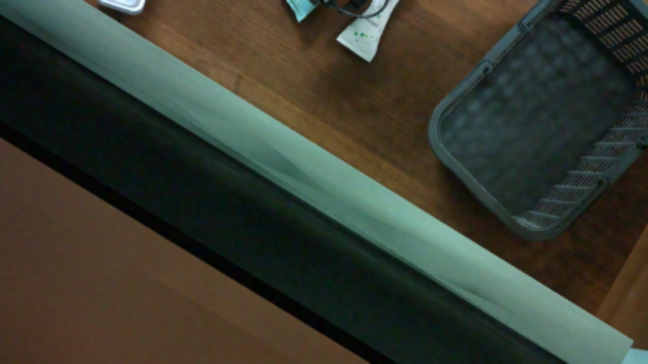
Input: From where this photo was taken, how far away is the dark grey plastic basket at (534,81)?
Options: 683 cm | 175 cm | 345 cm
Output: 345 cm
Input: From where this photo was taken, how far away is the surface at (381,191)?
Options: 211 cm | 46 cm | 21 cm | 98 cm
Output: 211 cm
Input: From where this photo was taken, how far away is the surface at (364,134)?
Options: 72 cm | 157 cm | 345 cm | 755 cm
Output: 345 cm
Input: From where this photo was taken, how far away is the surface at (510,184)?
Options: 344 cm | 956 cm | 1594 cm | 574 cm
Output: 344 cm
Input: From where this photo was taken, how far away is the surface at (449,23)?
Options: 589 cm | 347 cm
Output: 347 cm
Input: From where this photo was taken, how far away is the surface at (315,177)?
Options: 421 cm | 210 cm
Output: 210 cm
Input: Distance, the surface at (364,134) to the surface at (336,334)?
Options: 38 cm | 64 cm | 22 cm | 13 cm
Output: 38 cm
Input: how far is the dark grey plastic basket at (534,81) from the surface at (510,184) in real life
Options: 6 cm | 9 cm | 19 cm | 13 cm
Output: 19 cm
